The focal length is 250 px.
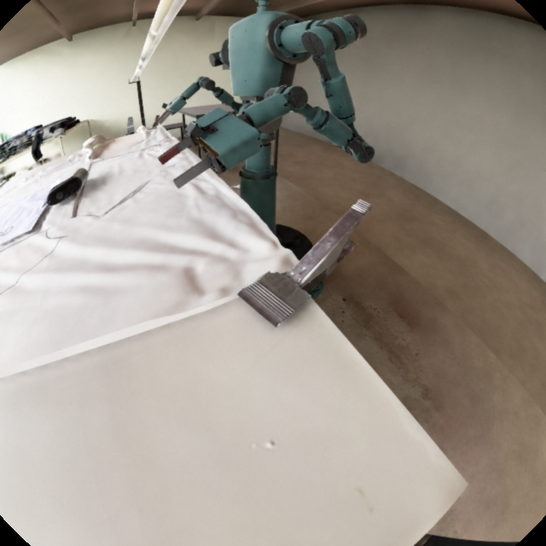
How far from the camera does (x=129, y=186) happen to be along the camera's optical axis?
1.804 feet

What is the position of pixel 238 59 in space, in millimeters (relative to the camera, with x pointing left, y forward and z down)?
(117, 632, -726)

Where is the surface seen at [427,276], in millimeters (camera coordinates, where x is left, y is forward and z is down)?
(-1124, 1590, 28)

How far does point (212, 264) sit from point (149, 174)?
0.464 metres

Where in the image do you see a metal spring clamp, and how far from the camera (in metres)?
(284, 294), 0.296 metres

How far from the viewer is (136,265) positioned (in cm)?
32.4

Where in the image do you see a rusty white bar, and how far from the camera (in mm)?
[160,18], 162 mm

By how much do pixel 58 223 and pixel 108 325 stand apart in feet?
1.261

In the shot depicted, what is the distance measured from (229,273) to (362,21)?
64.4 centimetres

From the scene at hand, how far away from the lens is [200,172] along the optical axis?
37.8 centimetres

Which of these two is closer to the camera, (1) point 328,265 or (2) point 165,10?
(2) point 165,10

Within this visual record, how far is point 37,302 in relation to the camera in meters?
0.257

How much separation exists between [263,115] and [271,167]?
0.594 meters

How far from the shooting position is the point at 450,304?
1396 millimetres

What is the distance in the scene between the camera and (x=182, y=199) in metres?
0.471

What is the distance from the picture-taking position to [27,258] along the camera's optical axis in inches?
12.73

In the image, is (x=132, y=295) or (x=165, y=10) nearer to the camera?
(x=165, y=10)

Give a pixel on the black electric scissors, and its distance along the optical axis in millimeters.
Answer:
(72, 182), 489 millimeters

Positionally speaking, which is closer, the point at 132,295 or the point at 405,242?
the point at 132,295

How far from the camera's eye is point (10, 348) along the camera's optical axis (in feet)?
0.636
